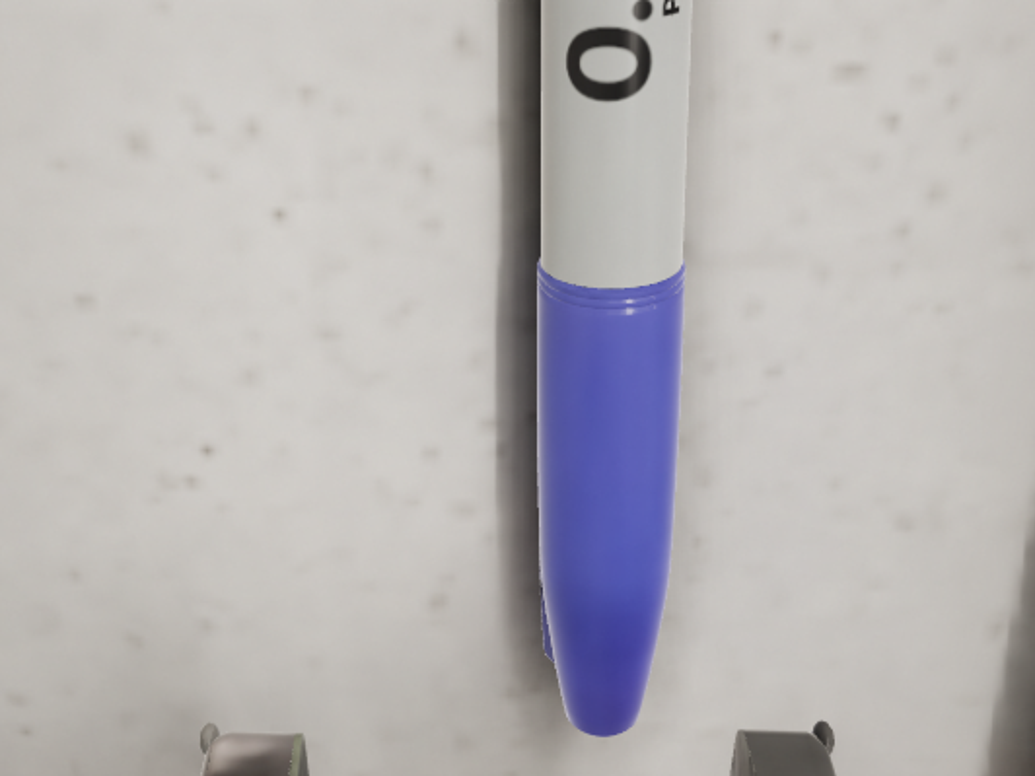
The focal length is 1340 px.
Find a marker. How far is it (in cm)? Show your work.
Position in the image: (613, 84)
Edges: (541, 143), (686, 143)
Apparent size = 686 - 541 = 145 px
Actual size ~ 1.1 cm
Distance = focal length * actual size / apparent size = 1340 * 1.1 / 145 = 10.2 cm
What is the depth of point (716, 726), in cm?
15.1
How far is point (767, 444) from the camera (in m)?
0.132
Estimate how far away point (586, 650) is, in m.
0.128
